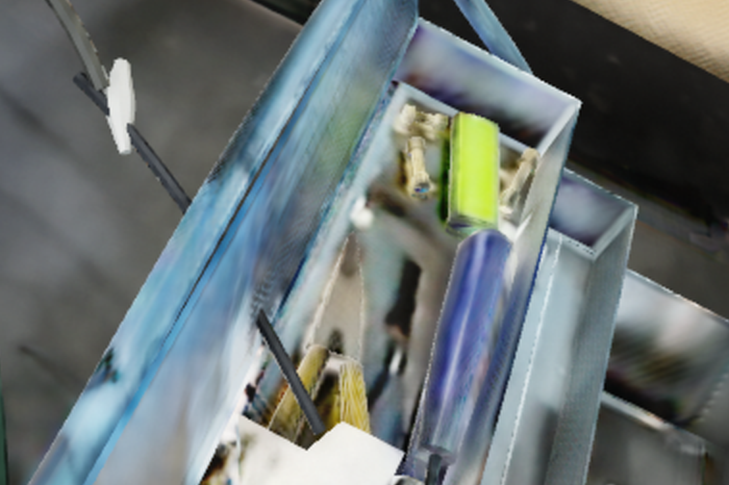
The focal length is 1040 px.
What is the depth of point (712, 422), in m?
0.74
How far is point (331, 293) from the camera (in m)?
0.47
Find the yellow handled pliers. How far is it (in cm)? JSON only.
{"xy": [324, 341], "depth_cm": 45.3}
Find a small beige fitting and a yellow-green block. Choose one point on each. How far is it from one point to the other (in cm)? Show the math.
Small beige fitting: at (514, 189), depth ≈ 56.0 cm
Yellow-green block: at (474, 193), depth ≈ 54.0 cm
Gap in the image plane ≈ 2.2 cm
Depth gap = 56.0 − 54.0 = 2.0 cm
Straight-line distance = √(gap in the image plane² + depth gap²) = √(2.2² + 2.0²) = 3.0 cm
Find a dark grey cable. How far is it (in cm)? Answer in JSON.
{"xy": [77, 39], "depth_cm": 38.3}
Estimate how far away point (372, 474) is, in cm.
41.6
